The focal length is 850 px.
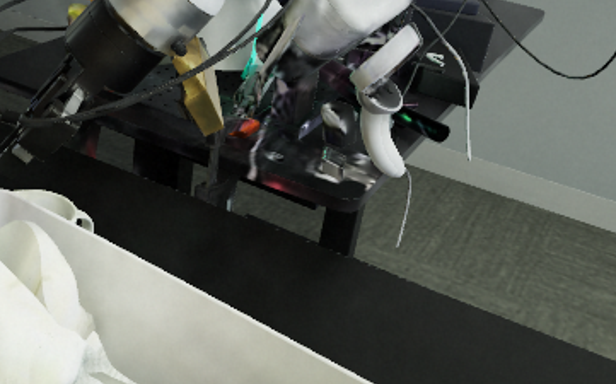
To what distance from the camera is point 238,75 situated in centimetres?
130.6

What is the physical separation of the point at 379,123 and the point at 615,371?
1.258 ft

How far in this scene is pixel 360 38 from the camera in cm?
103.8

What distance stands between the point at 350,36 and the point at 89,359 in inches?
22.71

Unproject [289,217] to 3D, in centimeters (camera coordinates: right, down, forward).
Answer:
(-5.9, 7.8, 259.7)

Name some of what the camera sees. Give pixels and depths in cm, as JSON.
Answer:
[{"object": "vr controller", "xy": [388, 58], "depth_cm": 99.4}]

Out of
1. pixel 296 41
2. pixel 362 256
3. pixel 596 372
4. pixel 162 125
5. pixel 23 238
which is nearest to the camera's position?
pixel 23 238

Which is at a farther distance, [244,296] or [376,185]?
[376,185]

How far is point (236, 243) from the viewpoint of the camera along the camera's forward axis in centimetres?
98.8

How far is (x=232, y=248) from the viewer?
3.203ft

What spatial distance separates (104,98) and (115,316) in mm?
591

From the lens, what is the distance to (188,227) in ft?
3.275

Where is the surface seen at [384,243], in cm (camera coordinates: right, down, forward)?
(22.4, 15.3, 256.4)

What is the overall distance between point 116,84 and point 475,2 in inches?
36.56

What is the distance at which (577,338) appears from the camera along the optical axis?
229.8cm

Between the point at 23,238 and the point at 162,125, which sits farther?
the point at 162,125

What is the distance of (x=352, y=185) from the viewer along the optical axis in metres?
1.072

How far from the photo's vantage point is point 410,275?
242.5cm
